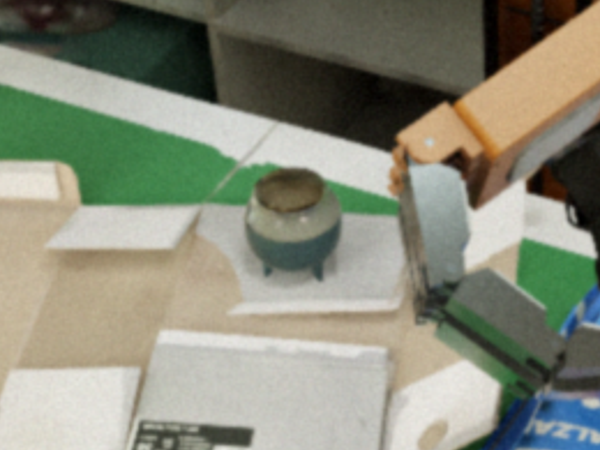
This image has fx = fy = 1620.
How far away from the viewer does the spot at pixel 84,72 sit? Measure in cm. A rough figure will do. 165 centimeters
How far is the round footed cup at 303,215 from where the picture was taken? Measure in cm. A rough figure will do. 131 centimeters
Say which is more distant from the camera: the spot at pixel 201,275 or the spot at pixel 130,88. The spot at pixel 130,88
